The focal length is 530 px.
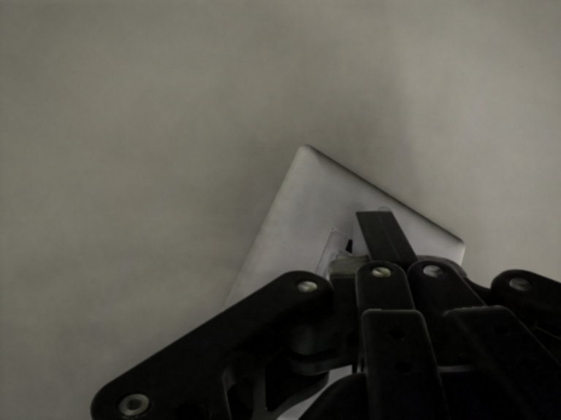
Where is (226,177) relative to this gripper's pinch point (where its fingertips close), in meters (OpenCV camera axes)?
(-0.048, -0.020, 0.008)

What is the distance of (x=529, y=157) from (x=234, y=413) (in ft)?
0.619

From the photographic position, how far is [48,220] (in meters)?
0.155

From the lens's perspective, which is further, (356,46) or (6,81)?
(356,46)

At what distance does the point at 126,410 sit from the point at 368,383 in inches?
1.55

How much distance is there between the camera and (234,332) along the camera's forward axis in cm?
10.4

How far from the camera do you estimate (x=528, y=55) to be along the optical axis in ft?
0.859

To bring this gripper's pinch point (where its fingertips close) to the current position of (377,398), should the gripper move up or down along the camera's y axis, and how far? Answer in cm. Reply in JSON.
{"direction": "down", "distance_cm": 2.0}

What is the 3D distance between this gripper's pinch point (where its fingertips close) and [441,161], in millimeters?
66

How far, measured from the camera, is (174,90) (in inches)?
7.23

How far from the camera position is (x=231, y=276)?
17.0 centimetres

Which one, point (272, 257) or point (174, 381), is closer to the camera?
point (174, 381)

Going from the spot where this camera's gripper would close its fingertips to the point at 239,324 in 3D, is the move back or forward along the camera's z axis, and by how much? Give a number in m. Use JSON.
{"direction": "back", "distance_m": 0.066}

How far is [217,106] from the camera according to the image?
188 mm

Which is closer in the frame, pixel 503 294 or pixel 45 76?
pixel 503 294

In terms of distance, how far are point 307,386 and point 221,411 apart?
4.2 centimetres

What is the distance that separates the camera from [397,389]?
0.084m

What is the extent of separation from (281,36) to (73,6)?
0.076m

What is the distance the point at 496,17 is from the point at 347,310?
0.672 ft

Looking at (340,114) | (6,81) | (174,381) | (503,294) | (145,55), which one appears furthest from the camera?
(340,114)

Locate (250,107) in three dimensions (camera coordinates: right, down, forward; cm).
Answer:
(-1.1, -3.7, 19.3)

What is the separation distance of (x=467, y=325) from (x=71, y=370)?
0.105m

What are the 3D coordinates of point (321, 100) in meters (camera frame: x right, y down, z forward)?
(0.016, -0.042, 0.206)

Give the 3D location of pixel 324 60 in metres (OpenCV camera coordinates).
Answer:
(0.018, -0.060, 0.213)

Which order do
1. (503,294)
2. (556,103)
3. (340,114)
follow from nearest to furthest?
(503,294) → (340,114) → (556,103)

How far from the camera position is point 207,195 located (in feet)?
0.577

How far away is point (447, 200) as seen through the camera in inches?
8.38
